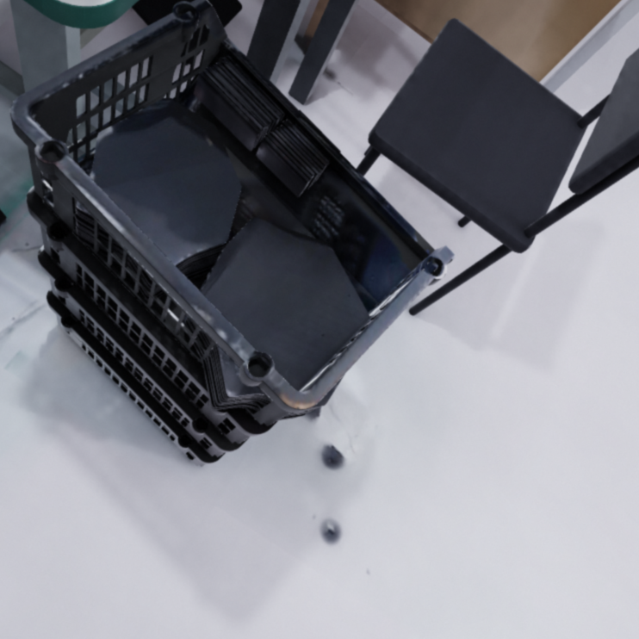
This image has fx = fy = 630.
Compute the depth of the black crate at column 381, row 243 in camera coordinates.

88.6 cm

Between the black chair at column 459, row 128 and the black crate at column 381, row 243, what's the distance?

43.9 cm

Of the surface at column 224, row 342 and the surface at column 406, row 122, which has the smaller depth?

the surface at column 224, row 342

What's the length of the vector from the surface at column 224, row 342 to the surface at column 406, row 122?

69.9 cm

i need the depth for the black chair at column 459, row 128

119.6 cm

